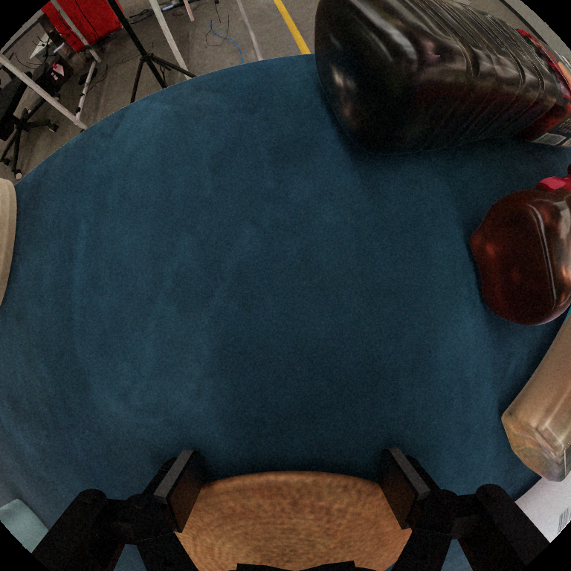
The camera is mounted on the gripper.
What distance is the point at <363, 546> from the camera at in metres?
0.09 metres
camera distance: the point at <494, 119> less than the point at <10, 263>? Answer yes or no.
Yes
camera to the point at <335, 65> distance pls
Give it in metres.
0.07 metres
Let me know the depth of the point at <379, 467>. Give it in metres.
0.10 metres
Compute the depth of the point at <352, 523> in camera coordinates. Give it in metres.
0.09 metres
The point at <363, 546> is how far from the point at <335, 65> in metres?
0.24 metres
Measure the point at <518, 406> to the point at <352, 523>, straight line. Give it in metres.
0.10 metres
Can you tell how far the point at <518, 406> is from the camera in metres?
0.08 metres
